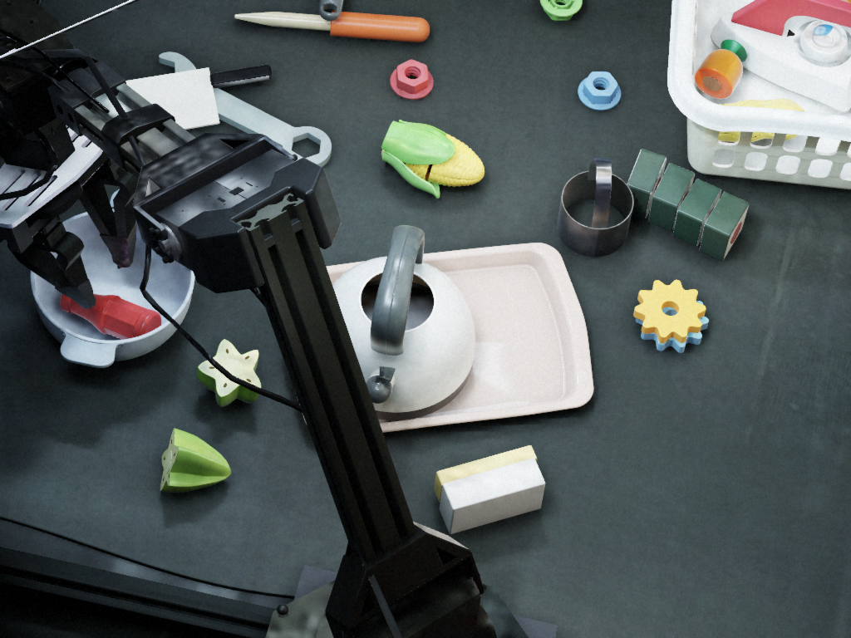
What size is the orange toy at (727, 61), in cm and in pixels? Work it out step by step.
Real span ≈ 4.7 cm
Edges: (706, 93), (739, 44)
Apparent span = sqrt((739 - 706)^2 + (93 - 44)^2) = 59 px
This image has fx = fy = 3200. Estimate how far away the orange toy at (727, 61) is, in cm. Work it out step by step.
Distance from the camera = focal length * real span / apparent span = 3200 * 4.7 / 59 = 254.9 cm
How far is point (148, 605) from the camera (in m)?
2.246
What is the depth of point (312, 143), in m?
2.492
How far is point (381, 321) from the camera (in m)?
2.275
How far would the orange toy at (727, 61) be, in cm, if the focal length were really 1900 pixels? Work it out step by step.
Distance from the camera = focal length * real span / apparent span = 1900 * 4.7 / 59 = 151.4 cm
